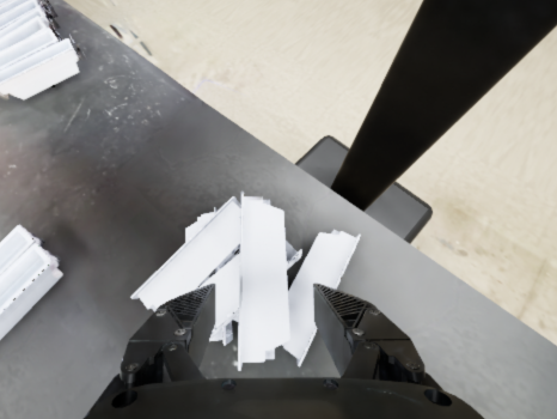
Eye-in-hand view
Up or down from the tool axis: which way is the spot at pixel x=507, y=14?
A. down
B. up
B

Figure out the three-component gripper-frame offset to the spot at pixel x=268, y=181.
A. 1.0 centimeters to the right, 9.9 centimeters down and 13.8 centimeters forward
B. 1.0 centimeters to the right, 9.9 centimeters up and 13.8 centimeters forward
B

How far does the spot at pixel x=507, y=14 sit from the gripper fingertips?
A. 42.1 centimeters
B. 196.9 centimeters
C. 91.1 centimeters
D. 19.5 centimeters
A

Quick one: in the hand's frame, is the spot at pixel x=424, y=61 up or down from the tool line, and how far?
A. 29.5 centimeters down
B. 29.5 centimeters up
B

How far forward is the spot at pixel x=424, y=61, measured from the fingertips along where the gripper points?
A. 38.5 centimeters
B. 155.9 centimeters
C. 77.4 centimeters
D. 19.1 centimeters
D

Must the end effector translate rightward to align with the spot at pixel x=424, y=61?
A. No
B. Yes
B

